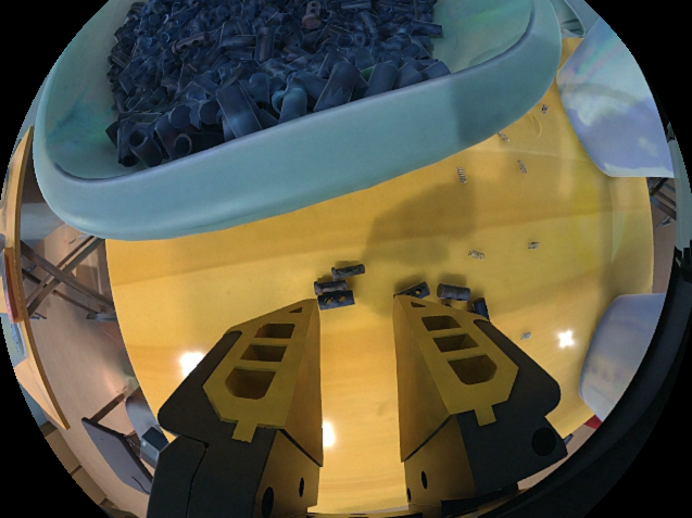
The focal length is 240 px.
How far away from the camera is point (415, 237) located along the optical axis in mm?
126

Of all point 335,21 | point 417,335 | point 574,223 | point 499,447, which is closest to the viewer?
point 499,447

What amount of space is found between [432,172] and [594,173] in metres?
0.18

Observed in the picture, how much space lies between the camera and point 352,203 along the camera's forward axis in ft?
0.41

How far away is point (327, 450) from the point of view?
134 mm

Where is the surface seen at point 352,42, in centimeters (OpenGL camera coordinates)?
(0.3, 11.7, -9.4)

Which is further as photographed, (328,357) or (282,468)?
(328,357)

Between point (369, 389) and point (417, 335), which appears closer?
point (417, 335)

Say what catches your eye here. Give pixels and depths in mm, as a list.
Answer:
- dark plug (309, 22): 57 mm
- pale teal basin (344, 148): 36 mm

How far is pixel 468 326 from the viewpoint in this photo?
0.06 m

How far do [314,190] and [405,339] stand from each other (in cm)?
5.5

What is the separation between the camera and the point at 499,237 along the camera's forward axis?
0.13 m

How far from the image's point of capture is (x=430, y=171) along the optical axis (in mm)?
123

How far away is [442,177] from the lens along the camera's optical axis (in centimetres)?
12.4

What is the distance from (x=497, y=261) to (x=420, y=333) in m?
0.10

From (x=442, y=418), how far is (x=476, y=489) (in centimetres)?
1.6

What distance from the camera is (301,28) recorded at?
0.295ft

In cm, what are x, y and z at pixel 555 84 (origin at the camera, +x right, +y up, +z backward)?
(19.1, 16.0, -11.8)
